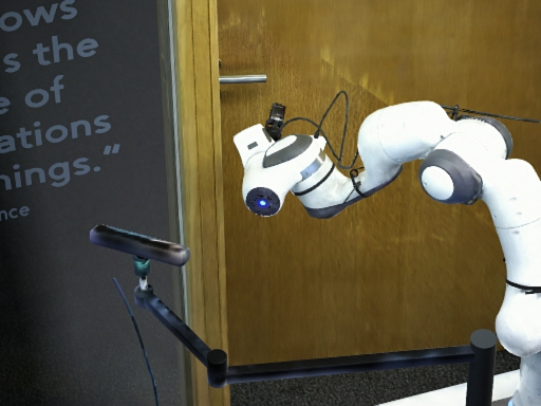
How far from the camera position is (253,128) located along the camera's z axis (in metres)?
4.285

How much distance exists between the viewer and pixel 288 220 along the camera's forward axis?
16.285 ft

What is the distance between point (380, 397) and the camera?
17.225ft

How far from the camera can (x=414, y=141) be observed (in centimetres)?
396.3

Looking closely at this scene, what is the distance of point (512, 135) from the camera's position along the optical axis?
4845mm

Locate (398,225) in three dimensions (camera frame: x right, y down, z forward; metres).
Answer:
(0.300, 0.053, 5.010)

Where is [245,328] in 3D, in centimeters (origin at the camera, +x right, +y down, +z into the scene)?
(-6.0, 30.4, 520.4)

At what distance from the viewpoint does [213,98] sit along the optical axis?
428.2cm

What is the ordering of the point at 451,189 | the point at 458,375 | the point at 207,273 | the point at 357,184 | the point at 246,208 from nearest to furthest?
1. the point at 451,189
2. the point at 357,184
3. the point at 207,273
4. the point at 246,208
5. the point at 458,375

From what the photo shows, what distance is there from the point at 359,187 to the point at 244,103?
62.4cm

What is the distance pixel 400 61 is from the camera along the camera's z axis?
15.290 feet

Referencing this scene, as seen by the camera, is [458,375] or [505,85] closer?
[505,85]

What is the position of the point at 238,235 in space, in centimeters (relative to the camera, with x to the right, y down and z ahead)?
(-7.5, 7.5, 498.1)

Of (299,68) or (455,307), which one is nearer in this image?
(299,68)

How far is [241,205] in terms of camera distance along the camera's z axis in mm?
4916

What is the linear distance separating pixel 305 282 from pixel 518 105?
705mm

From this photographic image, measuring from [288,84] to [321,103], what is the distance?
95 millimetres

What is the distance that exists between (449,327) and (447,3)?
3.350 ft

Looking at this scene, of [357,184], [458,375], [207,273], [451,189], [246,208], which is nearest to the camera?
[451,189]

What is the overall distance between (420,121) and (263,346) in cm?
142.8

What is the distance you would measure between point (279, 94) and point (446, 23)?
39.8 cm

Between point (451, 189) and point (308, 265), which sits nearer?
point (451, 189)

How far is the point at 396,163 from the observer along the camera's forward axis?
4.038 meters
